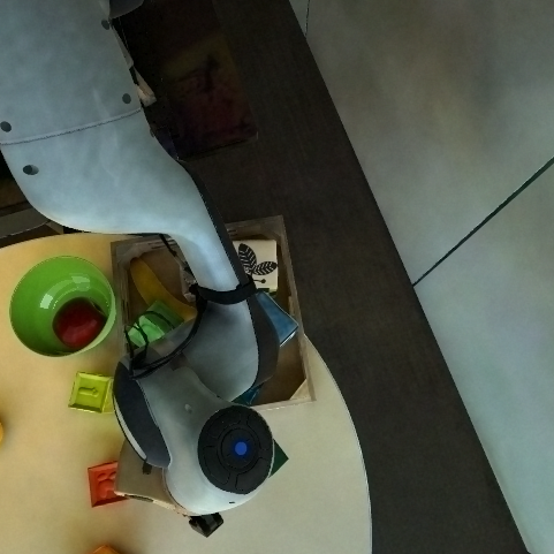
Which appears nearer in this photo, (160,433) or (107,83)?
(107,83)

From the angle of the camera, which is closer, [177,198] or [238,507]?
[177,198]

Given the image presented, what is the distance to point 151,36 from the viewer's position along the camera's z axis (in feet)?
3.27

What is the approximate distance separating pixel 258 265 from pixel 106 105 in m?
0.42

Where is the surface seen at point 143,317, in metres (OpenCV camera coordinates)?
(-0.198, 0.060, 0.725)

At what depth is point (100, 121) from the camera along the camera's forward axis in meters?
0.34

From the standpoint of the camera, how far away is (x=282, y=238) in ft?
2.58

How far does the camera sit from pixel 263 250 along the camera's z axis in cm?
74.9

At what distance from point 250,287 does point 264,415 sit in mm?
347

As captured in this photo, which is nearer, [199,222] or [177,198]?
[177,198]

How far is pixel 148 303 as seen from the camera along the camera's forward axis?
30.93 inches

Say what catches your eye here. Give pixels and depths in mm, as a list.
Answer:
- yellow banana [143,285]: 784 mm

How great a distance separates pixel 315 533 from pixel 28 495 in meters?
0.44

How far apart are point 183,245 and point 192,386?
13.3cm

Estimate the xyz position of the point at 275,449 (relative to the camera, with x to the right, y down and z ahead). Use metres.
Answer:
(-0.002, 0.213, 0.604)

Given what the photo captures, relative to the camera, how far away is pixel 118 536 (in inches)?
28.65

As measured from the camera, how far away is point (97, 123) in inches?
13.43

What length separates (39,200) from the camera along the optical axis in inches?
14.20
